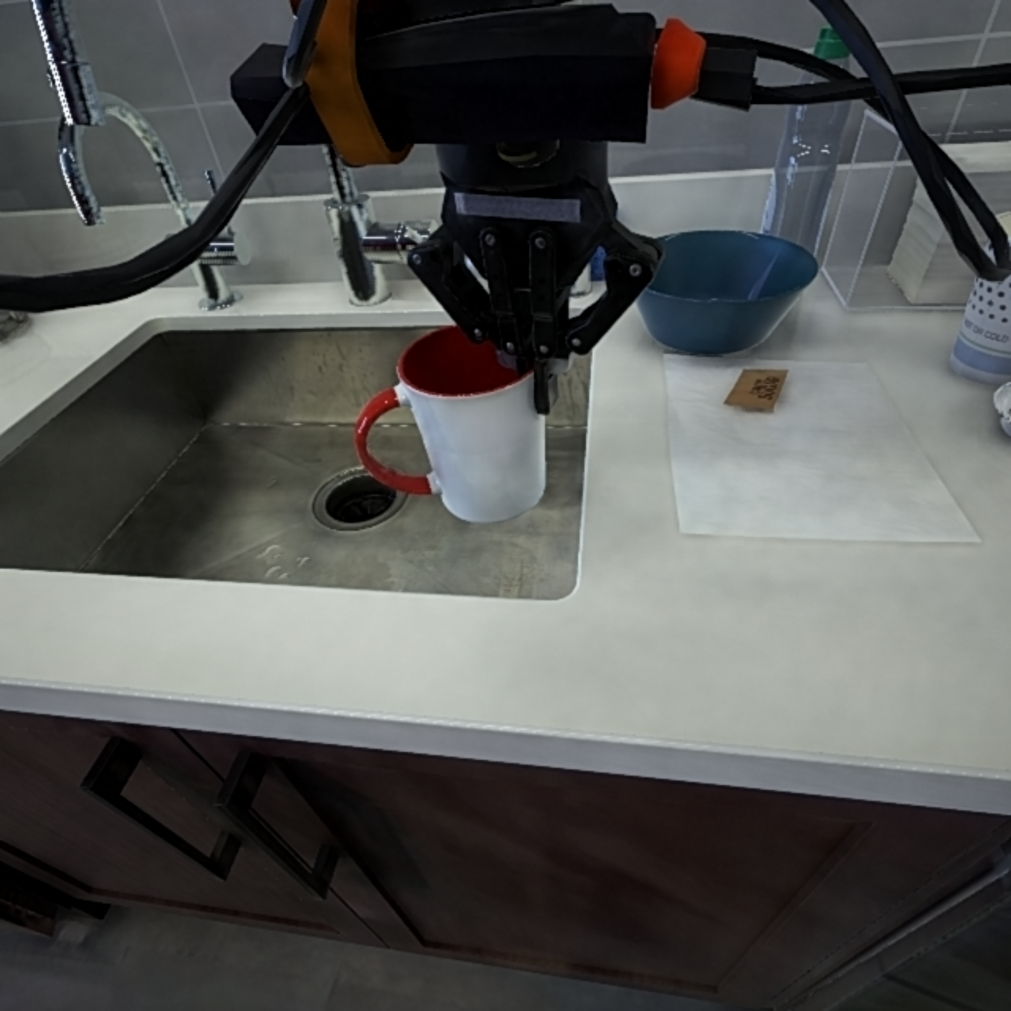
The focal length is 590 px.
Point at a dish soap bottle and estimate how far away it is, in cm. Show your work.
Pixel: (793, 218)
Opposite edges: (774, 166), (834, 179)
Size in the image = sqrt((834 - 774)^2 + (179 - 166)^2) = 61 px
Actual size: about 5.5 cm
Depth = focal length * actual size / size in the image = 590 * 5.5 / 61 = 53.2 cm
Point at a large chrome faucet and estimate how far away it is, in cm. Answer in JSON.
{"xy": [84, 95], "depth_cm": 46.5}
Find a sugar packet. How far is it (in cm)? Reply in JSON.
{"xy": [746, 390], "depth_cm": 49.8}
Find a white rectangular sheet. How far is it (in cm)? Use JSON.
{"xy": [809, 439], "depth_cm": 44.8}
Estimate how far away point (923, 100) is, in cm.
57.6
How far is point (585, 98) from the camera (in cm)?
15.3
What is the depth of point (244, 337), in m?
0.751
